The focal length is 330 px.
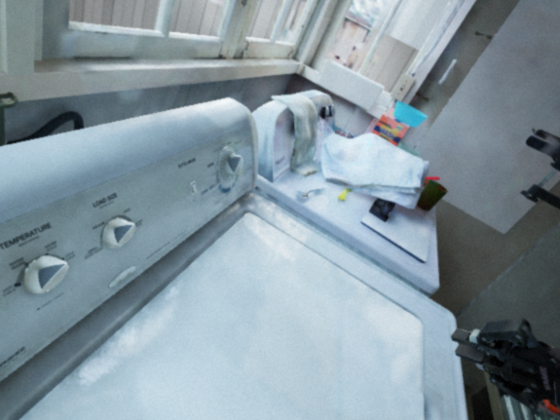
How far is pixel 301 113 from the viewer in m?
0.974

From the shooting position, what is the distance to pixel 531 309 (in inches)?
62.88

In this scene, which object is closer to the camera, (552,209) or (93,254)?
(93,254)

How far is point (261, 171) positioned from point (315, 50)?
3.046 ft

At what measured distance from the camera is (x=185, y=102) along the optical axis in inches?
36.26

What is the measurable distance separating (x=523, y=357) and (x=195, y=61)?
2.996 feet

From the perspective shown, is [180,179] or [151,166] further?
[180,179]

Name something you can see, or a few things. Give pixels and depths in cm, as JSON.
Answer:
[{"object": "small towel", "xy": [304, 129], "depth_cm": 99.6}, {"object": "green cup", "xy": [436, 190], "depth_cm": 113.5}, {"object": "knob", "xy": [37, 270], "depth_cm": 32.9}, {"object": "large white cloth", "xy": [359, 166], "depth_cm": 105.1}, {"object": "blue bowl", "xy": [402, 110], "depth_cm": 112.9}, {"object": "white board", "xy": [408, 224], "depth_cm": 101.8}]

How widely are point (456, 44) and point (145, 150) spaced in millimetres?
1381

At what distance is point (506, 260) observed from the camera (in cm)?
157.8

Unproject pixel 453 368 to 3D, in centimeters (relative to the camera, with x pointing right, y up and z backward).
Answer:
(32.1, -29.4, -61.7)

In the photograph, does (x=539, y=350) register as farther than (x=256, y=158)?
No

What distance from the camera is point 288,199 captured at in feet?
2.862

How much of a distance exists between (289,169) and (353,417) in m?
0.681

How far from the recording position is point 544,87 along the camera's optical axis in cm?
127.1

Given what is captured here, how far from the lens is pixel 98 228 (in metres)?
0.395

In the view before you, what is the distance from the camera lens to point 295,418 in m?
0.420

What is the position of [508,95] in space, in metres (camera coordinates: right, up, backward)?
(0.926, 0.462, -1.324)
